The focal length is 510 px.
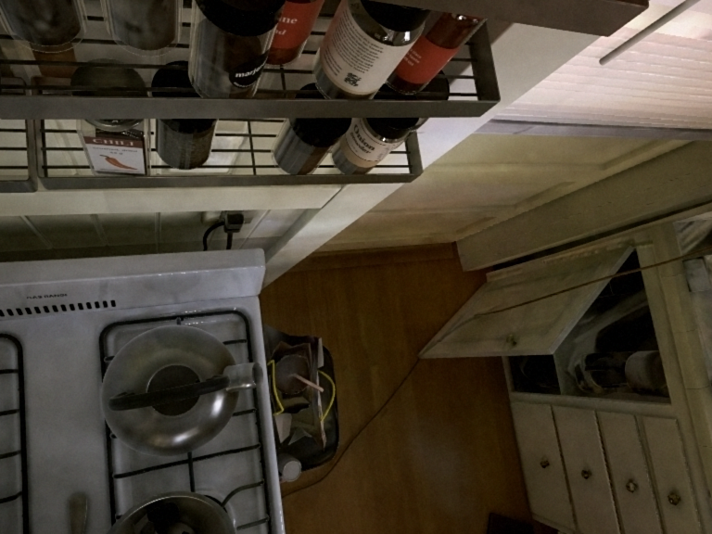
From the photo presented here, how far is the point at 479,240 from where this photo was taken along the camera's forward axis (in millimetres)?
2001

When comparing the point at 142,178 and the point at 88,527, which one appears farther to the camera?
the point at 88,527

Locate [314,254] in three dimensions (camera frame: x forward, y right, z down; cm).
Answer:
(192.4, -15.2, -4.7)

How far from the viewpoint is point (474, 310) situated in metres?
1.986

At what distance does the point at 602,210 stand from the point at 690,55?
0.819m

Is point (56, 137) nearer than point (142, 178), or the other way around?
point (142, 178)

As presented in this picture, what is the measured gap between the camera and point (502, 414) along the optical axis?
6.869 ft

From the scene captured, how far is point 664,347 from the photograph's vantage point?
55.28 inches

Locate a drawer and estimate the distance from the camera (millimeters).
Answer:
(544, 464), 1897 millimeters

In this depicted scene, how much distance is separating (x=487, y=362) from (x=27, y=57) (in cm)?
199.0

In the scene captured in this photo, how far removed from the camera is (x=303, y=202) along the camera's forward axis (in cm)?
75.0

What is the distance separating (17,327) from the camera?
0.783 metres

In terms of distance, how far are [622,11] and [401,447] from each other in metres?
1.857

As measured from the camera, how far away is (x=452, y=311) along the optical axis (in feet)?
6.880

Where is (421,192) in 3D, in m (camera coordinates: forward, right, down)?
(1.334, 0.175, -0.198)

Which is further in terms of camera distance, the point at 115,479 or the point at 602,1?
the point at 115,479

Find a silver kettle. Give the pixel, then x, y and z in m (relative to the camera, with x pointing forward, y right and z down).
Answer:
(157, 385), at (0.800, -0.305, 0.182)

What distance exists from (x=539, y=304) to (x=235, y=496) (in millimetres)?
1104

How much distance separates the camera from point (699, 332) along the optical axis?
133.1 centimetres
